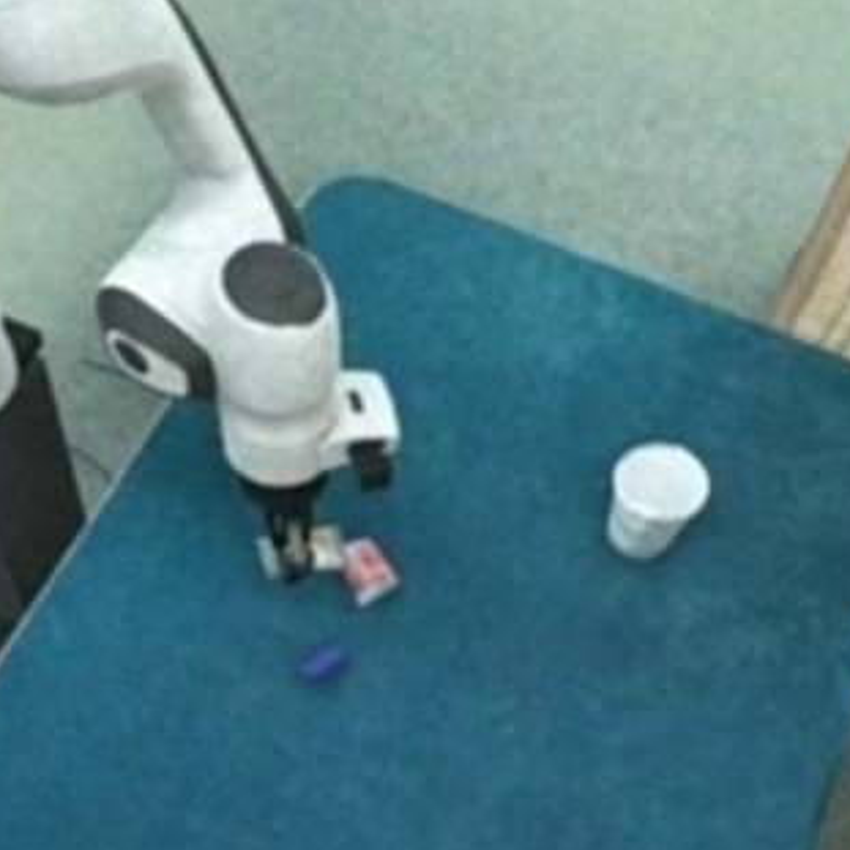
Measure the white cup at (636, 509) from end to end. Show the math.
Real span ~ 10.7 cm
Edges: (610, 540), (686, 453)
Apparent span = sqrt((686 - 610)**2 + (540 - 453)**2) = 116 px
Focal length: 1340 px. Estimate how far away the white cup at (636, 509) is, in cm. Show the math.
Distance = focal length * real span / apparent span = 1340 * 10.7 / 116 = 123.6 cm
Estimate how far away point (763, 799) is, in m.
1.160
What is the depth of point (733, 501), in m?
1.299
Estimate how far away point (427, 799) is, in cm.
114.6
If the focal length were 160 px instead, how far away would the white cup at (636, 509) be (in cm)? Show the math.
Distance = focal length * real span / apparent span = 160 * 10.7 / 116 = 14.8 cm
